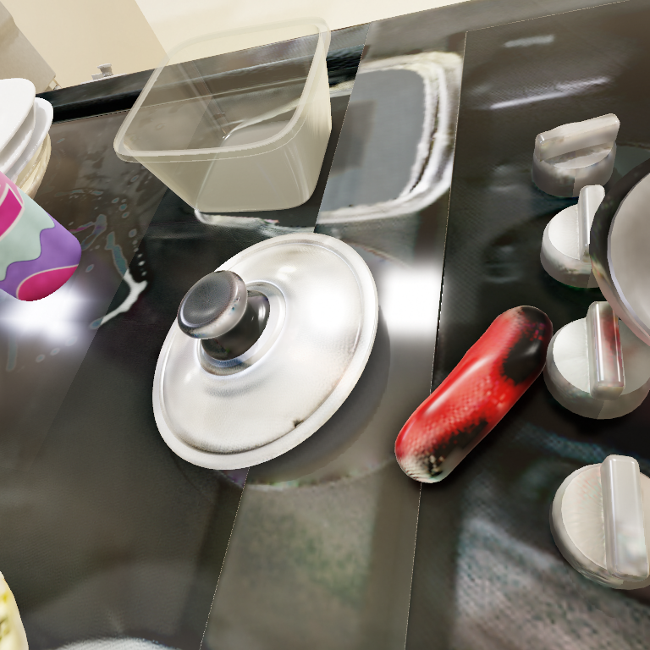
In this image, is the steel pot lid at pixel <294, 332> over 35 centimeters away from the camera? Answer yes or no.
No.
In this image, is the translucent food container at pixel <270, 145> over 10 centimeters away from the camera? Answer yes or no.
Yes.
In this image, is the point at <562, 173> over 13 centimeters away from the camera? Answer yes or no.
Yes.
